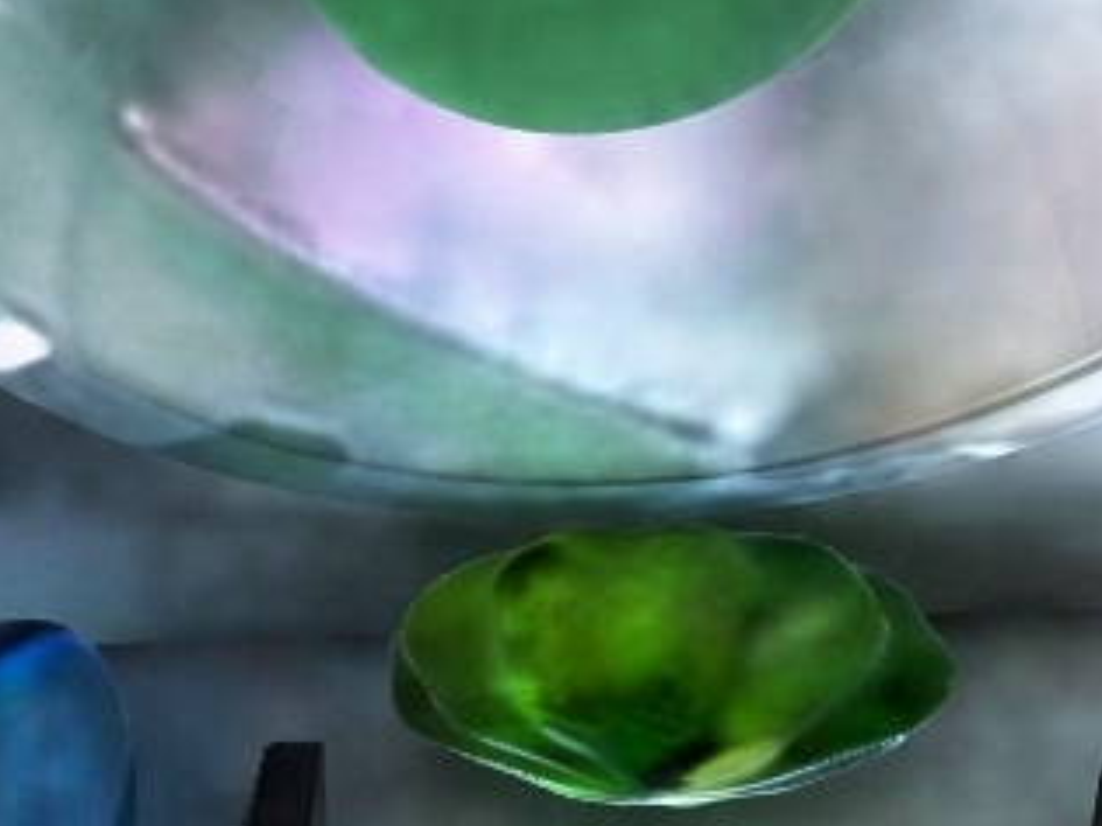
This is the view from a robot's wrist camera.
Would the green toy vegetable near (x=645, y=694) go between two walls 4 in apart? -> yep
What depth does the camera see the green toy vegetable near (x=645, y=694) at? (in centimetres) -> about 18.6 cm
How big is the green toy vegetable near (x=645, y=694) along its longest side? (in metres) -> about 0.074 m
